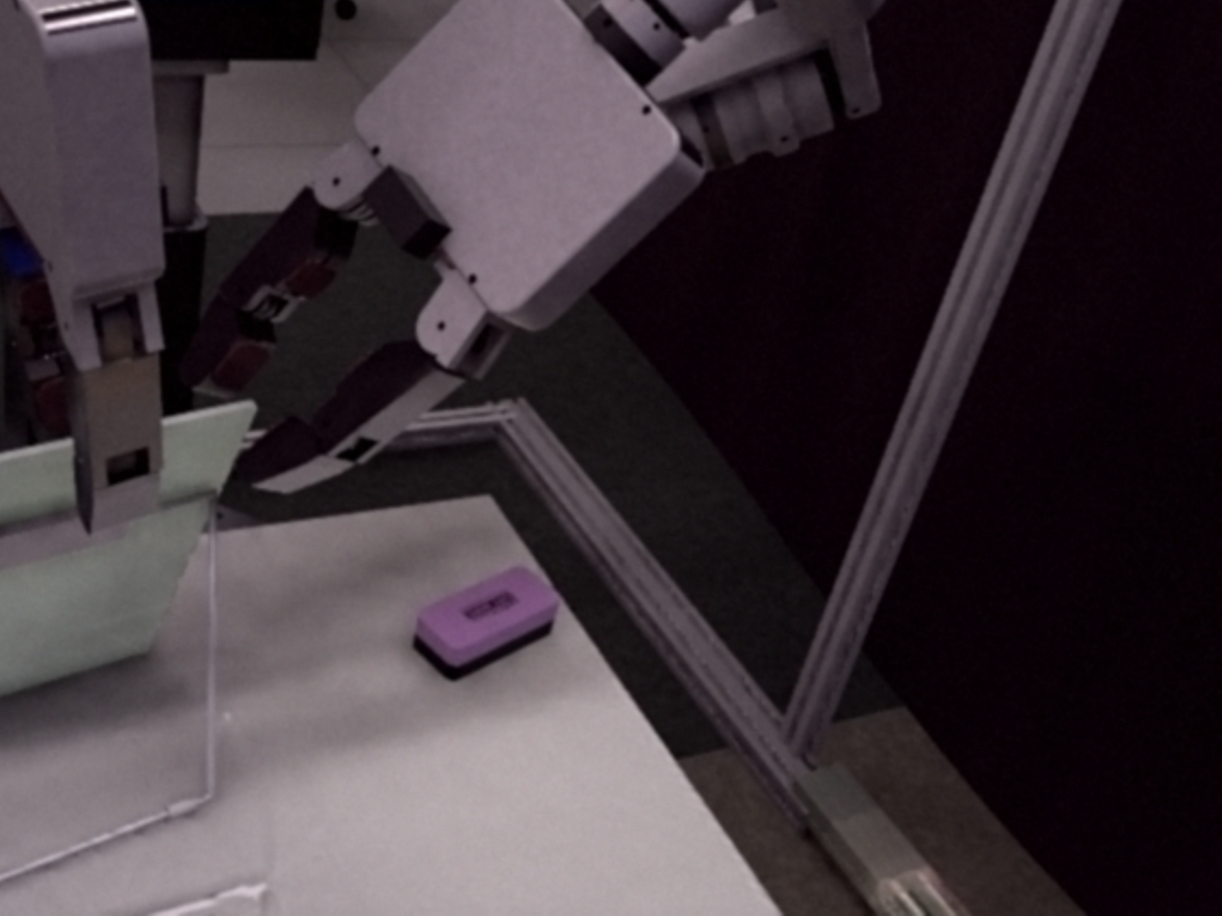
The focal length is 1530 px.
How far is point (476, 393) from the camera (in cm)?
258.0
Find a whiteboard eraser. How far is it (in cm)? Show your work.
Location: (528, 615)
Edge pixels: (419, 654), (550, 590)
Size in the image = √((550 − 419)² + (654 − 590)²) = 146 px
Real size ≈ 11.1 cm
Distance from the camera = focal length × real size ÷ size in the image = 1530 × 11.1 ÷ 146 = 116.3 cm
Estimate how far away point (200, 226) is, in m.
1.255
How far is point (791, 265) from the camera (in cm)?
231.3
